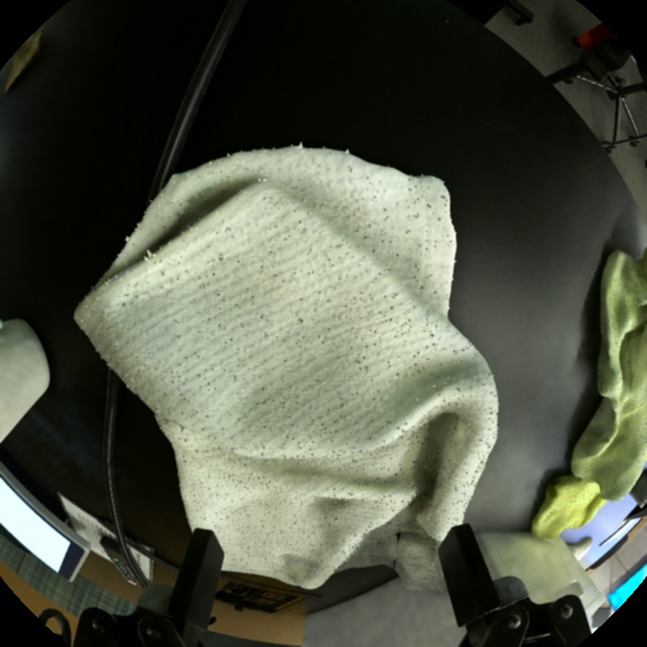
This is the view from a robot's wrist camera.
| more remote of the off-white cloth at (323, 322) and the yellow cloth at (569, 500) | the yellow cloth |
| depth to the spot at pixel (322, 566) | 174 mm |
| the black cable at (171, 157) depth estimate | 91 mm |
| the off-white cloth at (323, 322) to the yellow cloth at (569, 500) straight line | 319 mm |
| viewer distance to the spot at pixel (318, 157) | 90 mm |
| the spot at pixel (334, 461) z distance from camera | 137 mm |
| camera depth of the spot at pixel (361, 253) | 103 mm |
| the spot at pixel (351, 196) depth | 98 mm |
